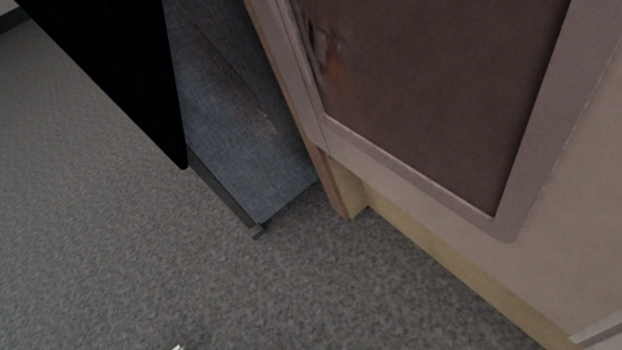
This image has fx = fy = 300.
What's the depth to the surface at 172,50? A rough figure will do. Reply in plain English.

15 inches.

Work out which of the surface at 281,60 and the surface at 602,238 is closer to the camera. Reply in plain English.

That's the surface at 602,238.

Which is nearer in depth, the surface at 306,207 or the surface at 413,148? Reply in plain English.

Going with the surface at 413,148.

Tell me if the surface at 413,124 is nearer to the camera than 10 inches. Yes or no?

yes

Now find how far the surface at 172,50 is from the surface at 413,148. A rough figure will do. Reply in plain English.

Straight line: 12 inches.

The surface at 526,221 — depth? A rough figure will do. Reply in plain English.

Depth: 7 inches.

